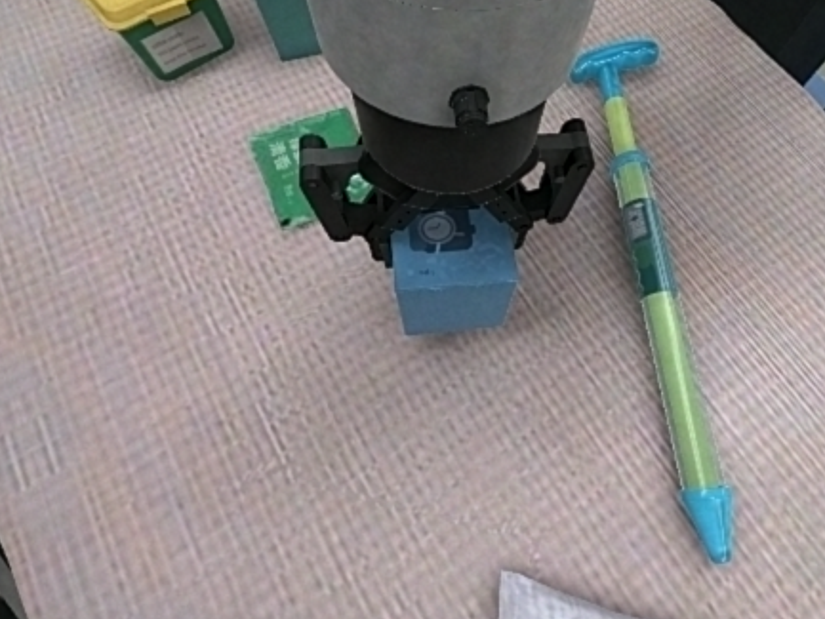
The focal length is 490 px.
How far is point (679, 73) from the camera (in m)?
0.465
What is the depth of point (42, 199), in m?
0.393
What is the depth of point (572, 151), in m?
0.230
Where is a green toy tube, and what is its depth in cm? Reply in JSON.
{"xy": [652, 250], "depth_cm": 36.5}
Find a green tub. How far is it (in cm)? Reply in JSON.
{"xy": [168, 35], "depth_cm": 40.6}
